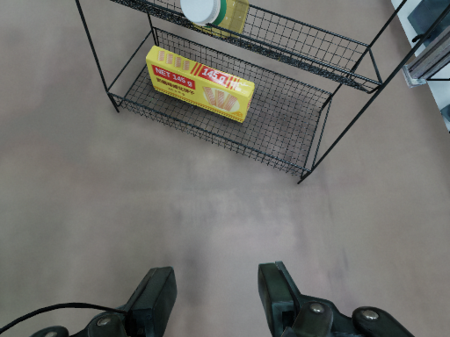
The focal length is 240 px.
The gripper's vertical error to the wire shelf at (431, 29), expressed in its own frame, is 194 mm up.
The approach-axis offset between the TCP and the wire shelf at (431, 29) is 49 mm.
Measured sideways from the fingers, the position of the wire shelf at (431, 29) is 186 mm to the right.
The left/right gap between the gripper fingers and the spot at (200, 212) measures 39 mm to the left.
